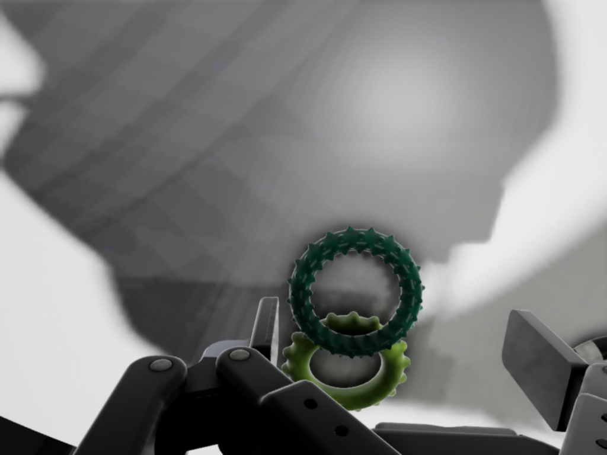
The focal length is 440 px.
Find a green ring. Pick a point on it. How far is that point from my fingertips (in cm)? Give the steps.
Where the fingertips would meet: at (386, 316), depth ≈ 16.8 cm
Green ring: at (370, 242), depth ≈ 19.1 cm
Forward = object depth − fingertip depth = 19.1 − 16.8 = 2.3 cm
Right of the fingertips ≈ -0.2 cm
Down from the fingertips ≈ -2.7 cm
Straight-line distance = √(forward² + right² + down²) = √(2.3² + (-0.2)² + (-2.7)²) = 3.6 cm
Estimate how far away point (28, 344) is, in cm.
23.2
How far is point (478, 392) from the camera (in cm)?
24.2
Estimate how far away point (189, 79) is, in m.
0.172
